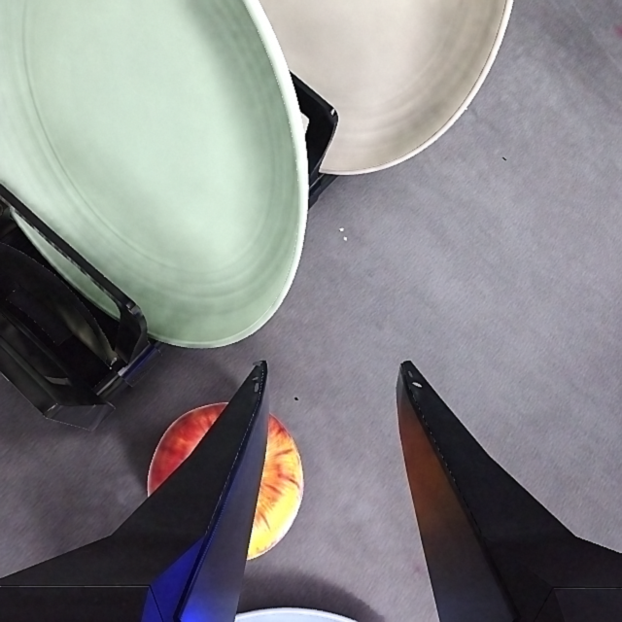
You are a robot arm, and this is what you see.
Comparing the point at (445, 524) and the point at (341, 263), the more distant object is the point at (341, 263).
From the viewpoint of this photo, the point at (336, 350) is 313 millimetres away.
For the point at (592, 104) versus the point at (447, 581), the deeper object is the point at (592, 104).
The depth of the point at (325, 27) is 286 millimetres.
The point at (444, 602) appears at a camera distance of 112 millimetres.
